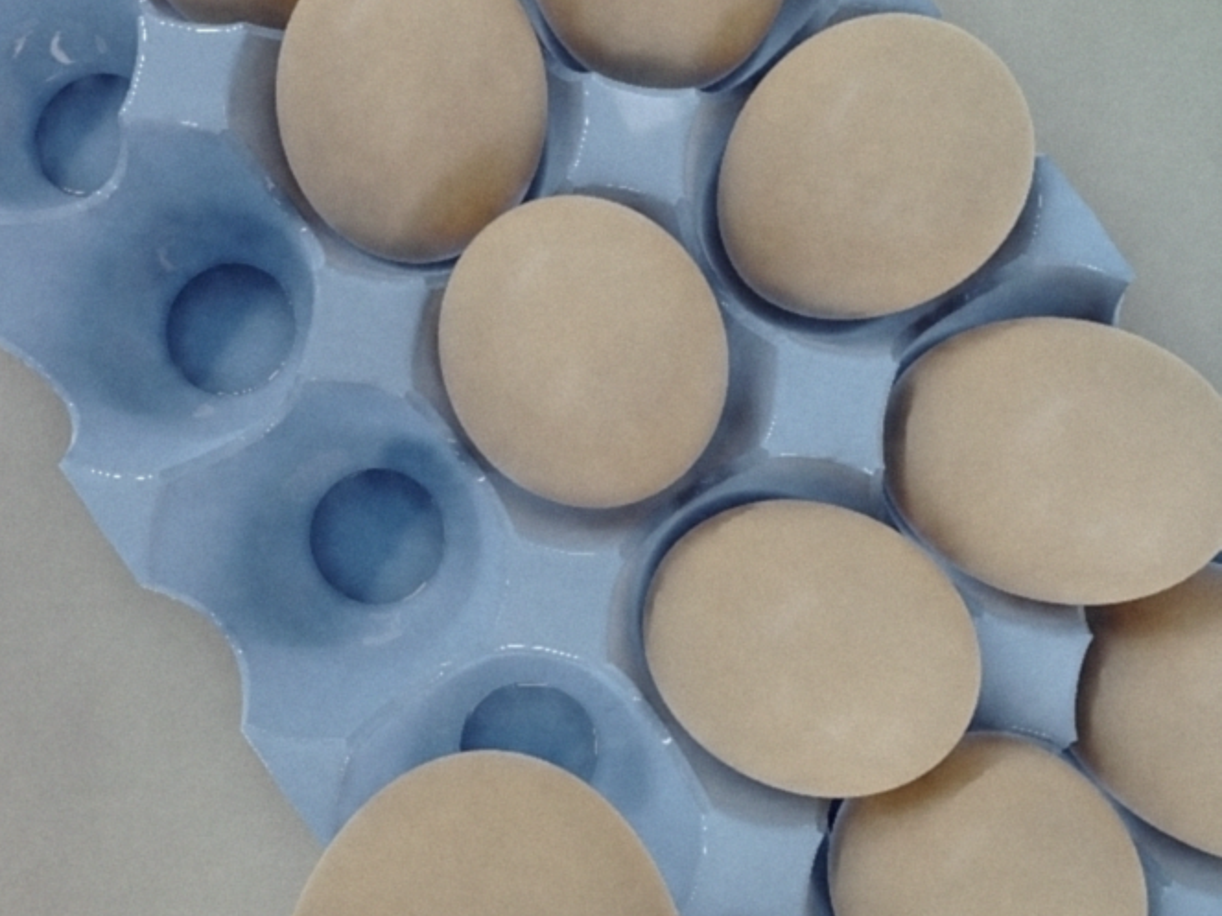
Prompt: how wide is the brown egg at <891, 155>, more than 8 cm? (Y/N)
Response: N

